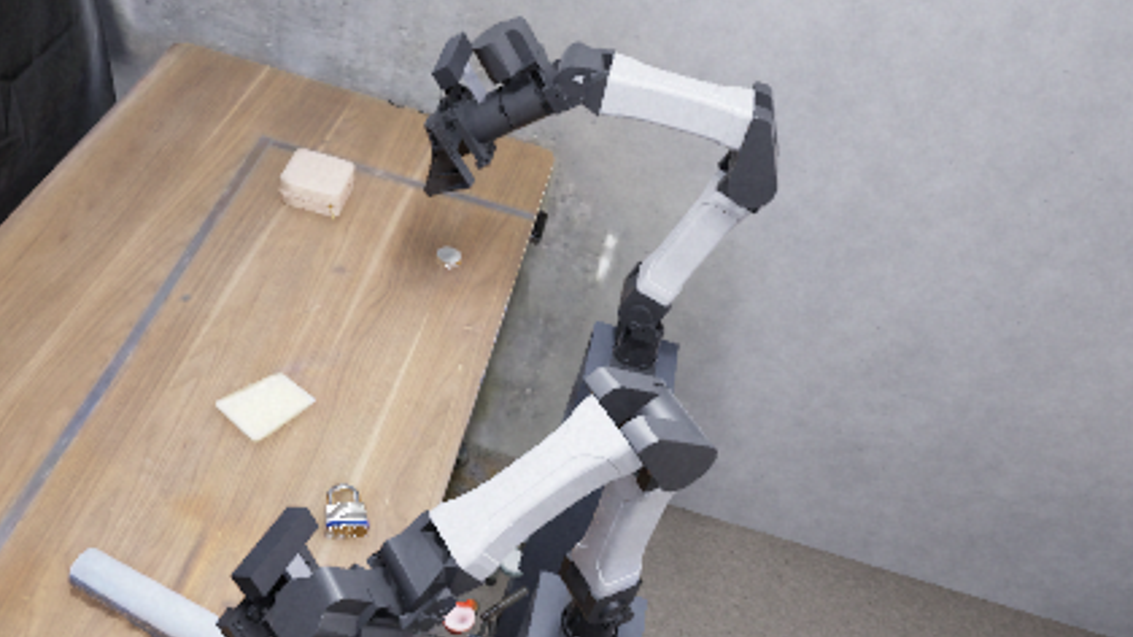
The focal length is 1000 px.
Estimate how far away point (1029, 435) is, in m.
2.15
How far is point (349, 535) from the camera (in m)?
1.24
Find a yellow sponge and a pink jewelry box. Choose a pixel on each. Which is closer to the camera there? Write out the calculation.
Yellow sponge: at (279, 395), depth: about 135.1 cm
Pink jewelry box: at (314, 171), depth: about 162.4 cm
Depths: 135.1 < 162.4
Closer to the camera: yellow sponge
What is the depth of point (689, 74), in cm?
173.5
